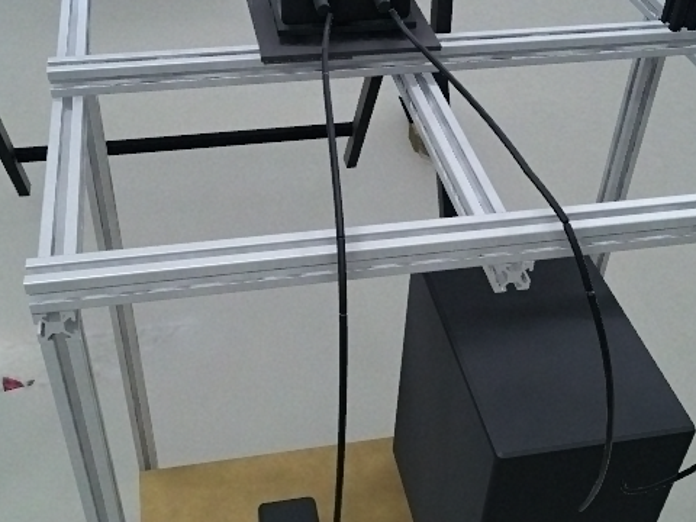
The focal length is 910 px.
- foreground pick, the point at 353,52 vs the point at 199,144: The point at 353,52.
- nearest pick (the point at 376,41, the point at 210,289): The point at 210,289.
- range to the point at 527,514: 0.707 meters.
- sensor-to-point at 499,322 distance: 0.762 meters.
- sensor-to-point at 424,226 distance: 0.476 meters.
